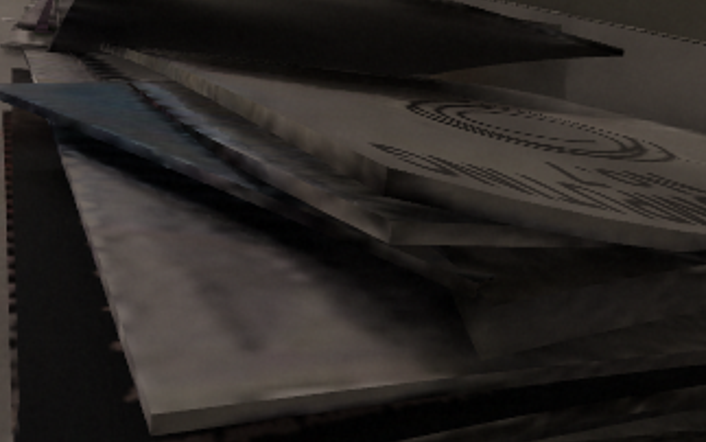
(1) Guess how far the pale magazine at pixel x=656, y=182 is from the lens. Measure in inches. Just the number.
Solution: 6.2
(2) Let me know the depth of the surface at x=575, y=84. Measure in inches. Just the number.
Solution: 14.3
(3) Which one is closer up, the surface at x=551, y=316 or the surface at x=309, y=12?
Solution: surface at x=551, y=316
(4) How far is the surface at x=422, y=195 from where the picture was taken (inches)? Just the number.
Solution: 3.4
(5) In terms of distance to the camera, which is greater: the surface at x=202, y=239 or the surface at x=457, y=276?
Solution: surface at x=202, y=239
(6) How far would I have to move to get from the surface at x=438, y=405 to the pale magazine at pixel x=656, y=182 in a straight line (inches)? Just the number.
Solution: 3.2
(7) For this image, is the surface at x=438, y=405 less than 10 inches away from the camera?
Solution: Yes
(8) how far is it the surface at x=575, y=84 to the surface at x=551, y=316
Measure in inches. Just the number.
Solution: 11.3
